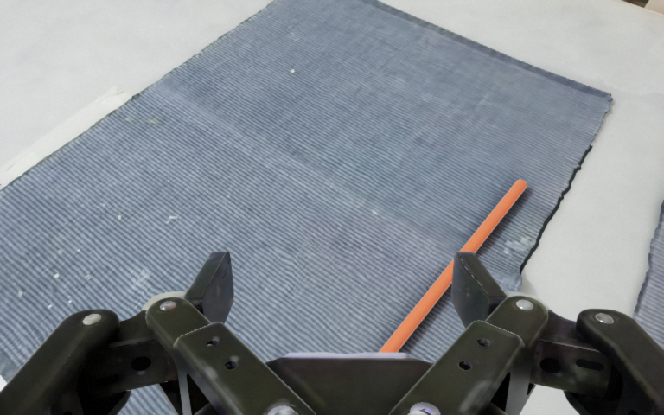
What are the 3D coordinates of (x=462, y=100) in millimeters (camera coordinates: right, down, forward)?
(112, -91, 353)

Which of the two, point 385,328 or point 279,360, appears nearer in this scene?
point 279,360

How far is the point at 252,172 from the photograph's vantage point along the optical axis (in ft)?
1.025

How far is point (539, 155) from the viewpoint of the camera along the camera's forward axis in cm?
32.2

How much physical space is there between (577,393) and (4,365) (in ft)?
0.941

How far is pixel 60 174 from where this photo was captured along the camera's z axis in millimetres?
312

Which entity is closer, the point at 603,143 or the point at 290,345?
the point at 290,345

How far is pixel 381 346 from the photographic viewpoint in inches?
9.63

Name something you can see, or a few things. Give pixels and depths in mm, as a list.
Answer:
- red orange tube [441, 281]: 257 mm

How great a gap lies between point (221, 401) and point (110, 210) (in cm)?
25.8

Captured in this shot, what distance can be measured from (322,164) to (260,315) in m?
0.122

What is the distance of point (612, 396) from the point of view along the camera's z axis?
113 mm

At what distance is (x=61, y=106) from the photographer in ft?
1.167

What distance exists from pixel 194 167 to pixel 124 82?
5.10 inches

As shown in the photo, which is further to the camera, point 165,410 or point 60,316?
point 60,316

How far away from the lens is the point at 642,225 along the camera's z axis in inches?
11.44

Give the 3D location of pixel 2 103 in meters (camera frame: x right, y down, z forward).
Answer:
(-0.285, -0.090, 0.358)

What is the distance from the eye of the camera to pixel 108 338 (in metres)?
0.107
